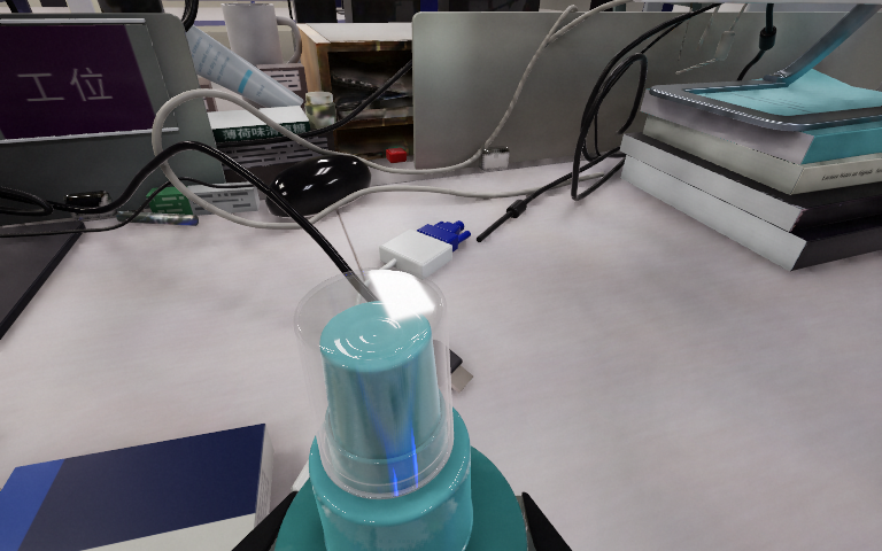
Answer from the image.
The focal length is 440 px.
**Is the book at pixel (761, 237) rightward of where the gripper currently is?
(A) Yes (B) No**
(A) Yes

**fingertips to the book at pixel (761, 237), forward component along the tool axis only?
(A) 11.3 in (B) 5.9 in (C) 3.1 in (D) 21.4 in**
(A) 11.3 in

